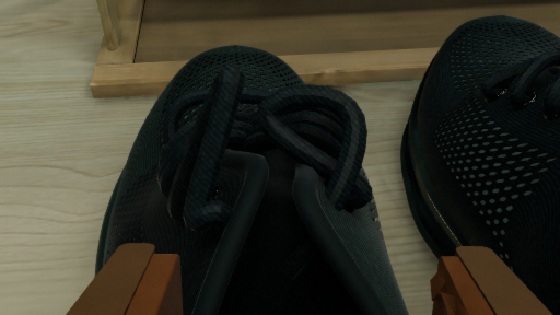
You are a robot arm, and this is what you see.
Between point <123, 111> and point <19, 208>, which is at greater depth? Answer in a sentence. Answer: The more distant is point <123, 111>.
In this picture, how far from the camera is point <231, 310>? Answer in a sentence. Answer: I'd say 11.7 cm.
whether point <248, 32> is farther from the viewer than point <205, 258> Answer: Yes.
What's the depth to point <387, 277>? Answer in a sentence. Answer: That's 11.6 cm.
Range to point <315, 22>? Answer in a sentence. Answer: I'd say 36.3 cm.
What is the Euclidean distance between point <231, 310> and point <205, 258>? Tell me briefly. Answer: Around 1.6 cm.
